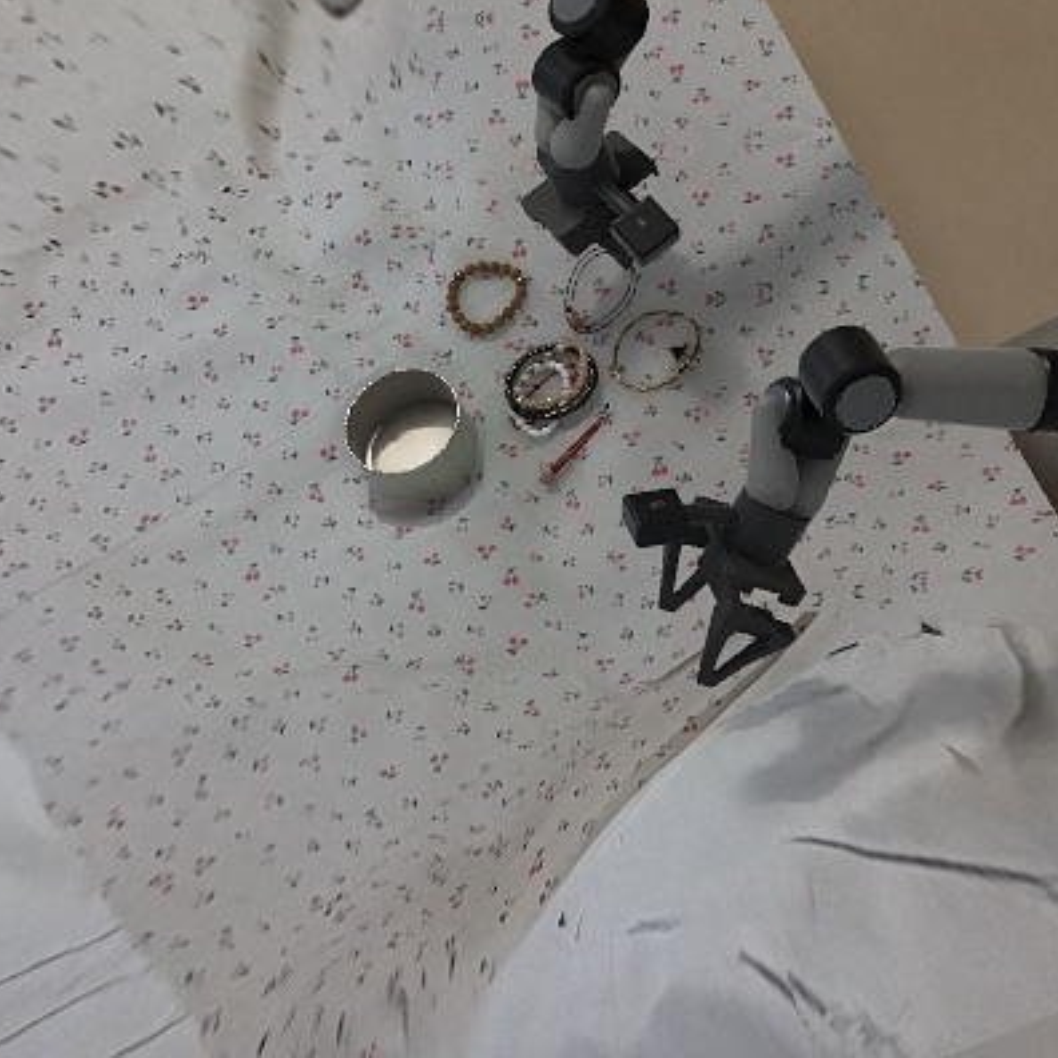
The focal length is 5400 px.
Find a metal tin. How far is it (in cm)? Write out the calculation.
Location: (418, 450)
Edge pixels: (375, 379), (446, 491)
Size in pixels = √((446 - 375)² + (491 - 379)²) = 133 px
Physical size ≈ 11.2 cm
Depth = focal length · physical size / size in pixels = 5400 · 11.2 / 133 = 454.7 cm
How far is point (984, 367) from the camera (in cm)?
399.5
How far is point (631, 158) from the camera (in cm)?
442.3
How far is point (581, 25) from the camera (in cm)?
430.3
